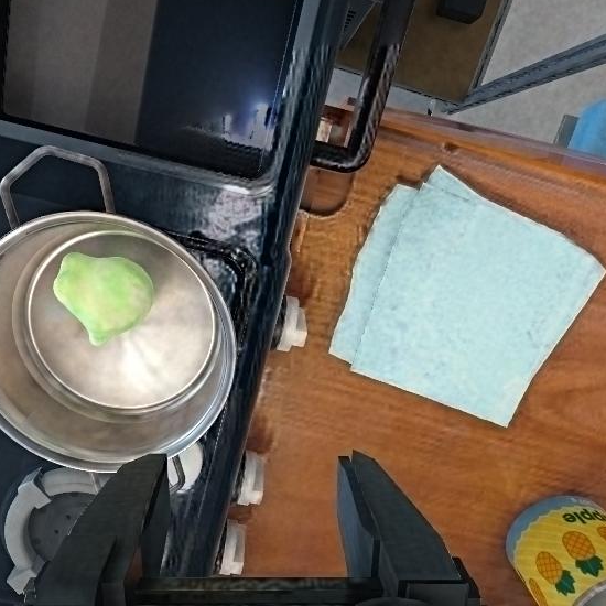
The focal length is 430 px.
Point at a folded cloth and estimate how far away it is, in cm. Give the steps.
Position in the image: (436, 310)
Opposite edges: (361, 249), (549, 353)
Span in pixels = √((549 − 361)² + (353 − 249)²) = 215 px
Real span ≈ 12.1 cm
Distance = focal length × real span / span in pixels = 430 × 12.1 / 215 = 24.2 cm
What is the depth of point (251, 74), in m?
0.197
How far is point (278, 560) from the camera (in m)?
0.278
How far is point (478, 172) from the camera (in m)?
0.219
